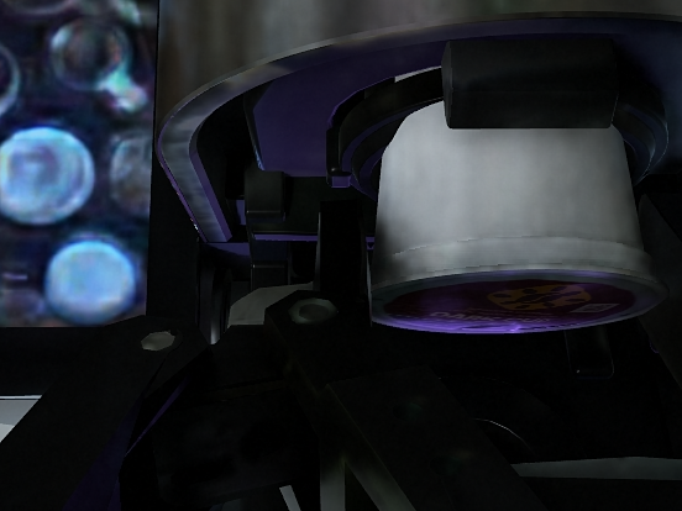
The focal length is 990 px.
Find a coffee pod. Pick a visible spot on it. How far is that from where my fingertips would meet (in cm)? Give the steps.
Where the fingertips would meet: pixel (492, 245), depth ≈ 17.2 cm
Coffee pod: pixel (455, 212), depth ≈ 14.3 cm
Ahead = object depth − fingertip depth = 14.3 − 17.2 = -2.9 cm
Right of the fingertips ≈ -0.9 cm
Down from the fingertips ≈ -0.5 cm
Straight-line distance = √(ahead² + right² + down²) = √((-2.9)² + (-0.9)² + (-0.5)²) = 3.1 cm
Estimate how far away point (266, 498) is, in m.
0.204
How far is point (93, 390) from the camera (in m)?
0.107
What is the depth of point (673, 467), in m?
0.100
